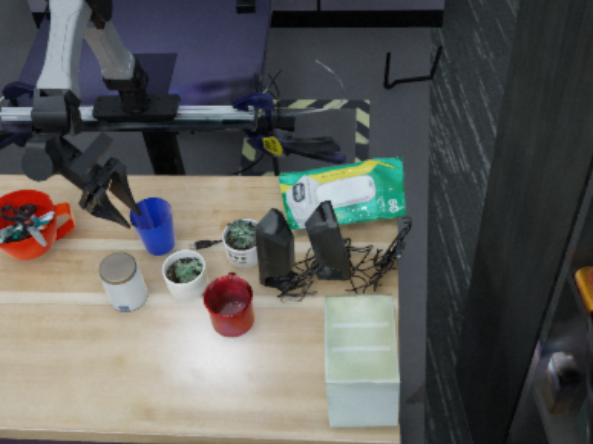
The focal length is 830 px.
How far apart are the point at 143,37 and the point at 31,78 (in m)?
0.302

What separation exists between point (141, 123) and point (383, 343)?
3.042ft

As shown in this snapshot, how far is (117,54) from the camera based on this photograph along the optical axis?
172.1 centimetres

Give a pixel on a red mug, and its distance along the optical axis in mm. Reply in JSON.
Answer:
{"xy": [235, 316], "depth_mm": 1449}

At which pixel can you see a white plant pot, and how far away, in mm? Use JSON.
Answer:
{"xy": [181, 284], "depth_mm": 1521}

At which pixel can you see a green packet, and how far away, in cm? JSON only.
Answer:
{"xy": [380, 187], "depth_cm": 165.5}

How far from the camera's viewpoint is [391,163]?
1.707 m

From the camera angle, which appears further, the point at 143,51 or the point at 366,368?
the point at 143,51

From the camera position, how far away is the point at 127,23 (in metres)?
2.196

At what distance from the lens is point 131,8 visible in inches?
88.10

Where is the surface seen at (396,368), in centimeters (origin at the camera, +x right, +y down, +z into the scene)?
(15.2, 22.4, 126.9)

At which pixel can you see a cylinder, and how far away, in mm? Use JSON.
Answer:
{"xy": [121, 282], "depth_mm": 1488}

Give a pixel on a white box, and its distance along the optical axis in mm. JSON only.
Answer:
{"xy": [362, 333], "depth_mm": 1314}

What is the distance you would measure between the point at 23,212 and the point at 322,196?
0.595 meters

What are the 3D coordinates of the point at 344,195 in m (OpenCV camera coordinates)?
(0.095, -0.054, 1.657)

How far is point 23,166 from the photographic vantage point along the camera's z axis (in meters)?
1.420

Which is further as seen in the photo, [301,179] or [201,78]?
[201,78]

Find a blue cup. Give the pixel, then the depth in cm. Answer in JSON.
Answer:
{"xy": [158, 221], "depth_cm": 165.2}

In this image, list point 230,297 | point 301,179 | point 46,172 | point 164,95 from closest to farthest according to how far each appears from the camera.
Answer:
1. point 46,172
2. point 230,297
3. point 301,179
4. point 164,95

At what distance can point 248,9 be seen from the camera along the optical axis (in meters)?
2.179

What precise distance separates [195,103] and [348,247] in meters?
0.600

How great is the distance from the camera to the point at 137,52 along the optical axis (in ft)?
6.940

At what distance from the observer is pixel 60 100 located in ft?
4.782
